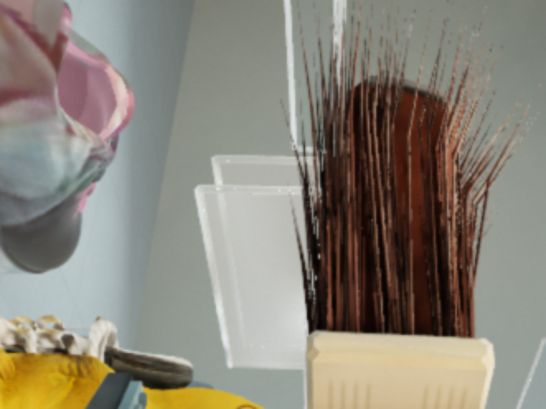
camera-to-brush at <393, 365> distance: 159 mm
deeper object, the spot at <380, 287> vs the spot at <103, 366>: the spot at <103, 366>
distance camera to the spot at <370, 360>: 159 mm
the spot at <233, 406> depth: 294 mm
